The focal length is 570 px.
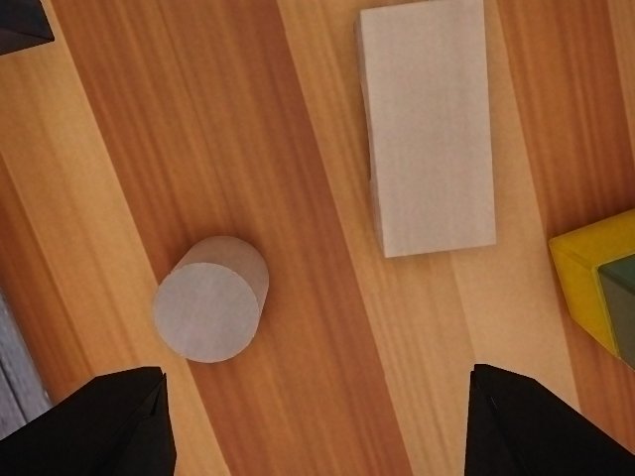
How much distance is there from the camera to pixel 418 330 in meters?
0.183

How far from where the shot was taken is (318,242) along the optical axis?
0.579 feet

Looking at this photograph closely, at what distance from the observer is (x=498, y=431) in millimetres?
79

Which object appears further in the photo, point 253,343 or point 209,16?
point 253,343

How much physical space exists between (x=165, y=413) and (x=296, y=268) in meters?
0.087

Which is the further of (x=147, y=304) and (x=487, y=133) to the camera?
(x=147, y=304)

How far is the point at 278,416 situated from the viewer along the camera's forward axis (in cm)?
19.1

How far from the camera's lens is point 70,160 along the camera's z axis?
0.171m

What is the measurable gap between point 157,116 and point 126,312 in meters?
0.063

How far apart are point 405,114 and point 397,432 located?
10.9cm

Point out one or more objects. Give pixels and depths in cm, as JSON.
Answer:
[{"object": "wooden cylinder", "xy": [221, 320], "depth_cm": 15.0}, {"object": "wooden arch block", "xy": [438, 79], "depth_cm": 13.7}]

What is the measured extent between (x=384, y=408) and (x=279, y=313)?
0.048 m

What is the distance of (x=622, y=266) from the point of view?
14.0 centimetres

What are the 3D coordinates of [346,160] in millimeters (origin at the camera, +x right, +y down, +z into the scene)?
(9, -23, 171)

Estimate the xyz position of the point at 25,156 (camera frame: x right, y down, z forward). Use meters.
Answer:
(-0.087, -0.024, 0.171)

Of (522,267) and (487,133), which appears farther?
(522,267)

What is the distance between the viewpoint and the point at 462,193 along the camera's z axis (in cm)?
14.4

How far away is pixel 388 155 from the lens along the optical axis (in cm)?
14.1
